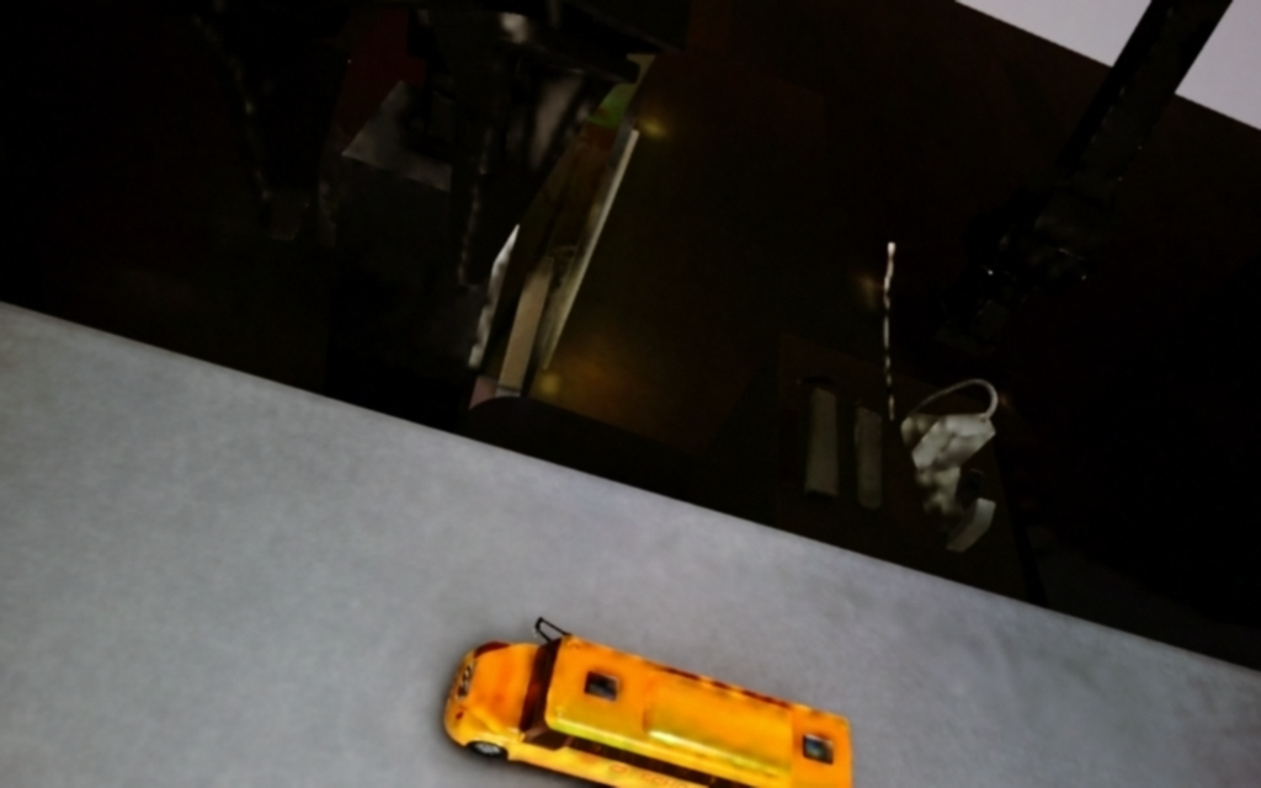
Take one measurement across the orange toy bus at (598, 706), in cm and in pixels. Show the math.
Real size ≈ 19.3 cm
Endpoints: (457, 674), (850, 763)
Size in pixels = √((850 - 457)² + (763 - 674)²) = 403 px
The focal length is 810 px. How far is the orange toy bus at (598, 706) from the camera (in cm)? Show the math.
Depth = focal length · real size / size in pixels = 810 · 19.3 / 403 = 38.8 cm
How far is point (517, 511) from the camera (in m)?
0.49
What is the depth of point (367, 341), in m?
0.81
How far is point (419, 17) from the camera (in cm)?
58.7
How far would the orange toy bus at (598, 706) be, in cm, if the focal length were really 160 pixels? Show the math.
Depth = focal length · real size / size in pixels = 160 · 19.3 / 403 = 7.7 cm
